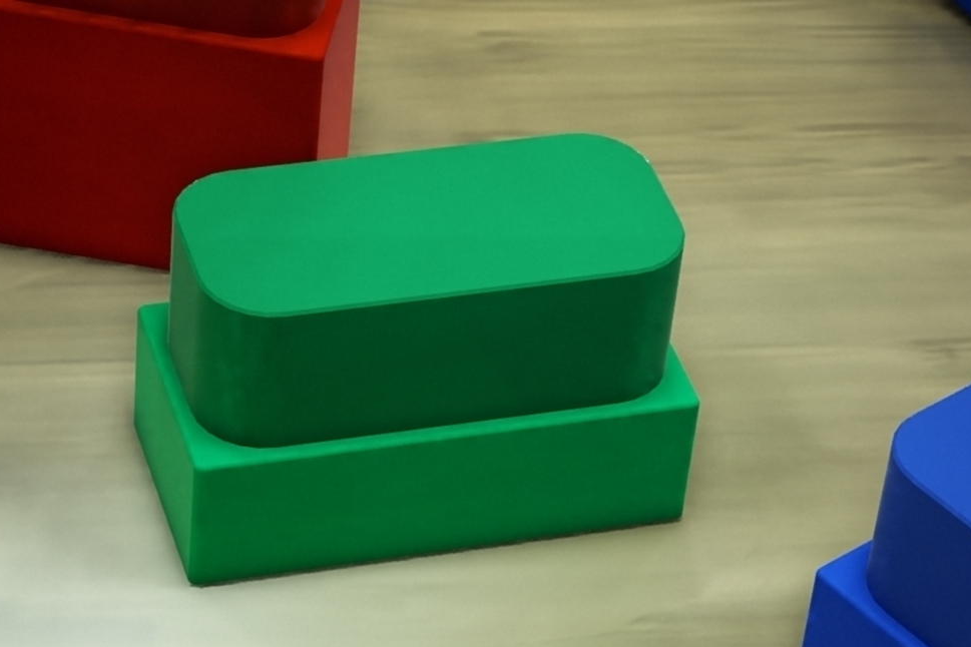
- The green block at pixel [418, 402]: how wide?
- 6.6 centimetres.
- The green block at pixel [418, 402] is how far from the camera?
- 47.5 centimetres.
